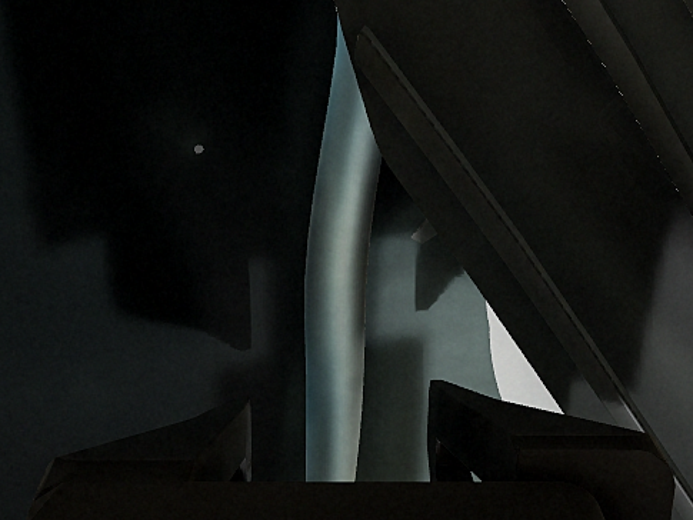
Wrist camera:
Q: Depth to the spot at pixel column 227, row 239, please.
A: 229mm
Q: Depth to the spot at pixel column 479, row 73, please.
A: 176mm
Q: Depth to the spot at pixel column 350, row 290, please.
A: 219mm
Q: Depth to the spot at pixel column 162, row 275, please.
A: 228mm
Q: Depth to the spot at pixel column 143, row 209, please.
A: 221mm
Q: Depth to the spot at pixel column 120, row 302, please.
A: 228mm
